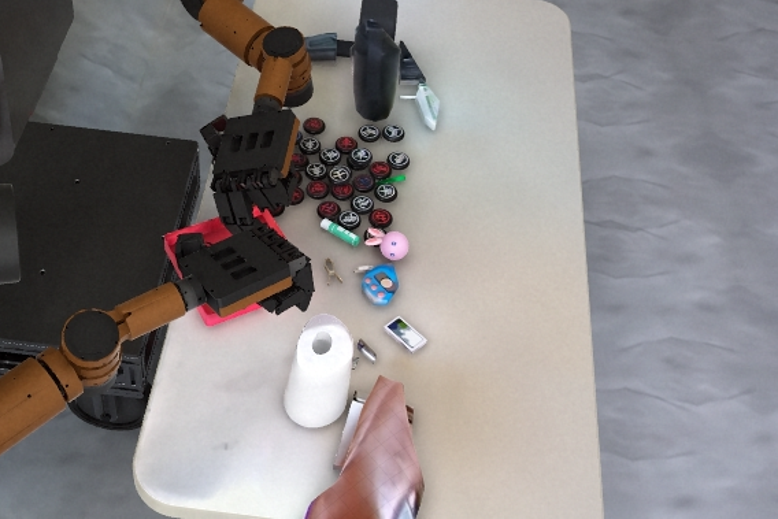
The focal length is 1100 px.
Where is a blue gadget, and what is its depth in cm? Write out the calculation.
Location: (381, 285)
Edge pixels: (364, 290), (398, 280)
Span in pixels = √((398 − 364)² + (290 − 280)²) = 35 px
Actual span ≈ 6.3 cm
Distance = focal length × actual span ÷ span in pixels = 1100 × 6.3 ÷ 35 = 198.0 cm
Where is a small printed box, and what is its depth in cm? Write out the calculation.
Location: (414, 338)
Edge pixels: (390, 321), (420, 347)
Span in pixels = √((420 − 390)² + (347 − 321)²) = 40 px
Actual span ≈ 6.9 cm
Distance = focal length × actual span ÷ span in pixels = 1100 × 6.9 ÷ 40 = 189.8 cm
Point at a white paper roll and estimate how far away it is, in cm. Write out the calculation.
Location: (329, 341)
Edge pixels: (308, 427), (335, 317)
Span in pixels = √((335 − 308)² + (427 − 317)²) = 113 px
Actual span ≈ 17.6 cm
Distance = focal length × actual span ÷ span in pixels = 1100 × 17.6 ÷ 113 = 171.3 cm
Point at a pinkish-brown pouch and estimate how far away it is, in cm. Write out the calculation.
Location: (377, 464)
Edge pixels: (349, 448), (424, 489)
Span in pixels = √((424 − 349)² + (489 − 448)²) = 85 px
Actual span ≈ 12.6 cm
Distance = focal length × actual span ÷ span in pixels = 1100 × 12.6 ÷ 85 = 163.1 cm
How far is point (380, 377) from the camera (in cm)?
172.5
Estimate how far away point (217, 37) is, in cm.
203.0
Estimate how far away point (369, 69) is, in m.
2.132
